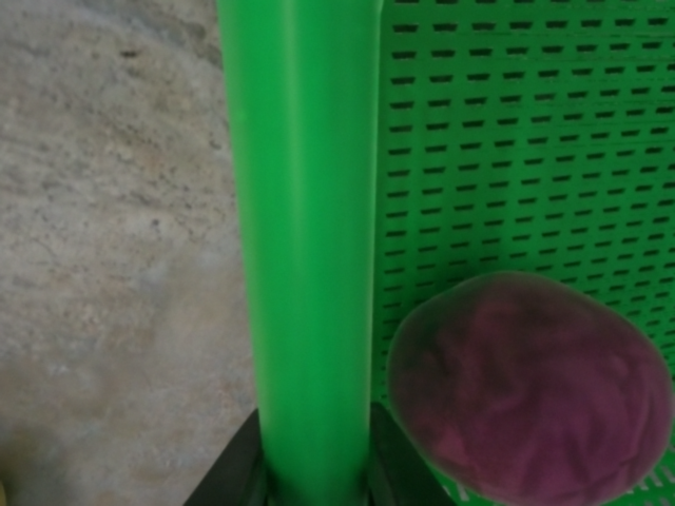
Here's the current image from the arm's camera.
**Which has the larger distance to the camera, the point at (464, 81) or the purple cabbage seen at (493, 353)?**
the point at (464, 81)

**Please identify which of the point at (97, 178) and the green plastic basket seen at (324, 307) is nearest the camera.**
the green plastic basket seen at (324, 307)

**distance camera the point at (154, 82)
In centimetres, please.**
13.9 cm

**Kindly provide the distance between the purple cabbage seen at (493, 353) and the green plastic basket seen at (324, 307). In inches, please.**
3.3 in

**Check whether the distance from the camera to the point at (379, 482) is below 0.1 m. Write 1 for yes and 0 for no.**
1

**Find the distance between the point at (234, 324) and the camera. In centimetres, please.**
17.7 cm

